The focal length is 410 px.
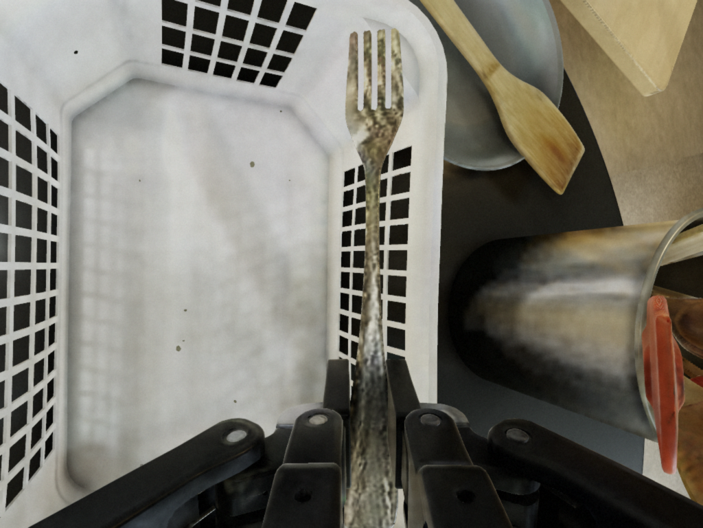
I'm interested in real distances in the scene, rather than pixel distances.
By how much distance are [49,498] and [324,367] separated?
16.7 centimetres

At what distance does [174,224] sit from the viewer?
0.26 m

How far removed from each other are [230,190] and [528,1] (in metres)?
0.32

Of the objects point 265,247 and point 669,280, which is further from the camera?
point 669,280

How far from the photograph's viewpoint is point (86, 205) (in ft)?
0.78

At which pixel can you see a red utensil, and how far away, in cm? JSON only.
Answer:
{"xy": [657, 330], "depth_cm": 11.0}

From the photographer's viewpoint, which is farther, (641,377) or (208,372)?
(208,372)

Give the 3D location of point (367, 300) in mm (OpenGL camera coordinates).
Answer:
(5, -12, -135)

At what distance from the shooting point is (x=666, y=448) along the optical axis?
0.11 meters

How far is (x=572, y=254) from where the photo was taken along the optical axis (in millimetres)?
261

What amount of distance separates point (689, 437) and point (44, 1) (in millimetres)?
319

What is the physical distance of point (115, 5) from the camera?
0.19 meters

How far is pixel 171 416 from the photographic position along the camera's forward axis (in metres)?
0.26

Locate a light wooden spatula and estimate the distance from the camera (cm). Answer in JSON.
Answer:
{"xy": [530, 105], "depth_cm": 35.2}

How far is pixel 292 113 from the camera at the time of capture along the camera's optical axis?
291 mm

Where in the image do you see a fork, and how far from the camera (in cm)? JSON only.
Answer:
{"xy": [381, 495], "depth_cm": 12.8}

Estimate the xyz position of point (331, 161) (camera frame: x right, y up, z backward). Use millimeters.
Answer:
(-14, 75, -300)

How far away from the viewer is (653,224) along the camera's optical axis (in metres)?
0.24

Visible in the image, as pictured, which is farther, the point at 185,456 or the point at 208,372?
the point at 208,372

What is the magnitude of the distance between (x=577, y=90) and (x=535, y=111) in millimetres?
1454
